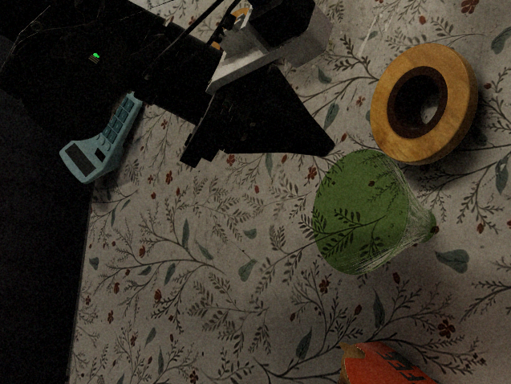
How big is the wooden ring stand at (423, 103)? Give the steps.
Physical size ≈ 10.0 cm
Edges: (396, 160), (451, 49)
Size in pixels = sqrt((451 - 396)^2 + (160 - 49)^2) = 124 px
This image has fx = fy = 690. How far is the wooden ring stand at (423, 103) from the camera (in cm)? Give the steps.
Depth = focal length * physical size / size in pixels = 690 * 10.0 / 124 = 55.6 cm
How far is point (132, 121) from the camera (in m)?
0.96
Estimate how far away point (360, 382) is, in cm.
47.6
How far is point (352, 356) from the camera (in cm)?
52.5
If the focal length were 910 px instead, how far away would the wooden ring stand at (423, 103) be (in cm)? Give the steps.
Depth = focal length * physical size / size in pixels = 910 * 10.0 / 124 = 73.4 cm
